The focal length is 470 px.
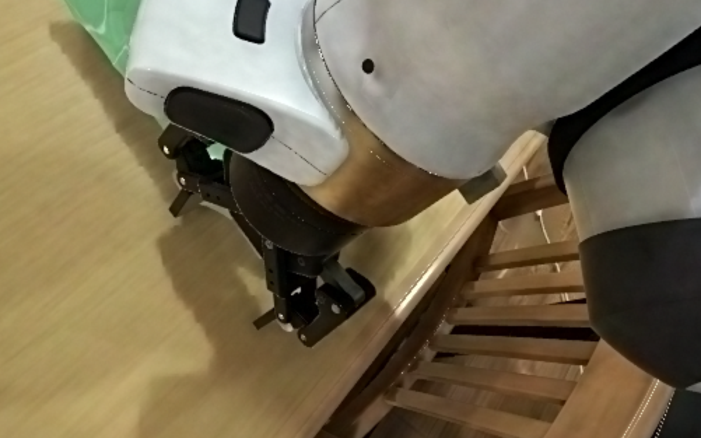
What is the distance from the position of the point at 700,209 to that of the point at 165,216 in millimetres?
321

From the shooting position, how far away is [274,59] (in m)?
0.16

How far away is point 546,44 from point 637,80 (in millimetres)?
53

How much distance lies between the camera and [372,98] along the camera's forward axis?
14.7 centimetres

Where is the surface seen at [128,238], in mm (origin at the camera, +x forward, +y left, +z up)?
(342, 141, -17)

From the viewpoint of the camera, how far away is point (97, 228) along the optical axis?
338 millimetres

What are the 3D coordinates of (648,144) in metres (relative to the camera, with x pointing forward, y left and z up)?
(0.137, -0.094, 0.023)

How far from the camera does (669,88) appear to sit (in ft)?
0.45

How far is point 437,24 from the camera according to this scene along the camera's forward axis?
0.12 metres

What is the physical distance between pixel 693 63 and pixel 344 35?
105 millimetres

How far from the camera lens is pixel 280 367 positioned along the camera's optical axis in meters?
0.35

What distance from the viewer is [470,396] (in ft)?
3.97

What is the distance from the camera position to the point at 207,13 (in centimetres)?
16.4

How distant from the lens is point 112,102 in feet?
1.20

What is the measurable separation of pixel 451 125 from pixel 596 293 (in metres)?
0.08

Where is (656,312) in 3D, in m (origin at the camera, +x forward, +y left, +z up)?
(0.124, -0.091, -0.028)
